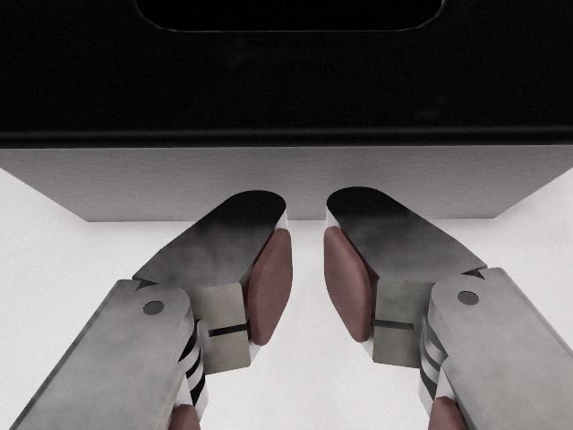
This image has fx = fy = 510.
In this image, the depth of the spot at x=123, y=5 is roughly 0.173 m.
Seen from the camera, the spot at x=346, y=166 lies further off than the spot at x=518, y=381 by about 0.077 m.
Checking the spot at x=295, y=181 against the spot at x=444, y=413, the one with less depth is the spot at x=444, y=413.
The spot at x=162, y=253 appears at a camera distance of 0.145 m.
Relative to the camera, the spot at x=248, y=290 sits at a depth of 0.139 m.
